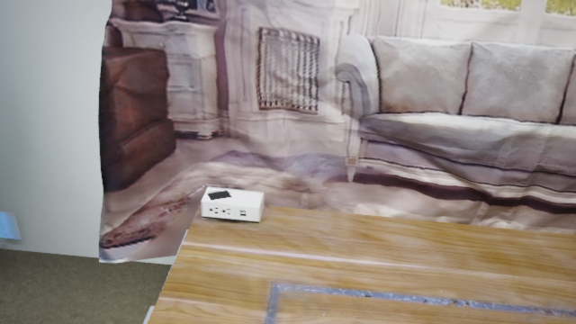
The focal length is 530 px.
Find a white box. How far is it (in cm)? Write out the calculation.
Pixel: (220, 200)
Edges: (200, 201), (263, 207)
Apparent span = √((263 - 200)² + (207 - 201)²) = 63 px
Real span ≈ 14.6 cm
Depth = focal length × real span / apparent span = 530 × 14.6 / 63 = 122.8 cm
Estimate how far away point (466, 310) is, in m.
1.032
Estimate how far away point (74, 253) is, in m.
2.401
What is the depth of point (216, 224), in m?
1.229
